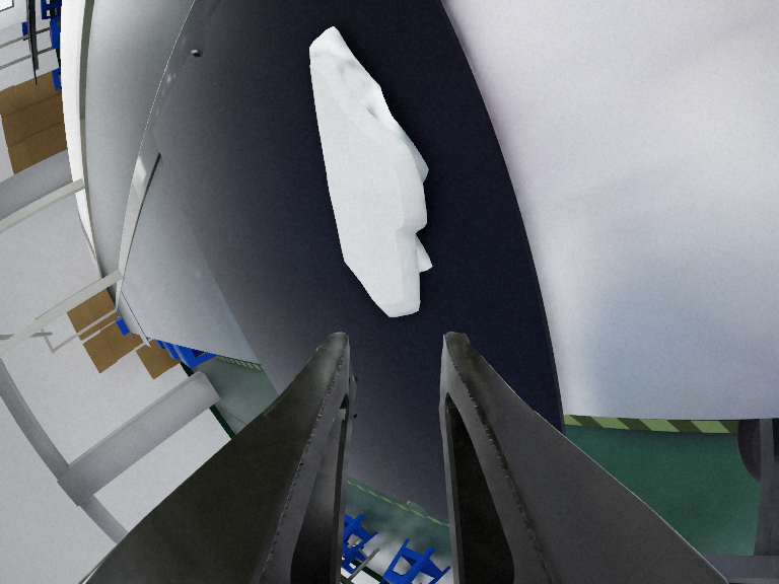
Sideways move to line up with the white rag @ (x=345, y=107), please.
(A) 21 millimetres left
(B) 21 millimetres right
A

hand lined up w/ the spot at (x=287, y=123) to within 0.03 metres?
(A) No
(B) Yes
A

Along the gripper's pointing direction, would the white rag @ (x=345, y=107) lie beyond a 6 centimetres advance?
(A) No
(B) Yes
B

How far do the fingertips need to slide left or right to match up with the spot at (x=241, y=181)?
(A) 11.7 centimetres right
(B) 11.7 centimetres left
B

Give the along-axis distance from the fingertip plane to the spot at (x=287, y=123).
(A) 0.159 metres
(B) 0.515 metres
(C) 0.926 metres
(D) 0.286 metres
A

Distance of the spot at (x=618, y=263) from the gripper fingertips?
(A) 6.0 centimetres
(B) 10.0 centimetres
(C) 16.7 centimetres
B

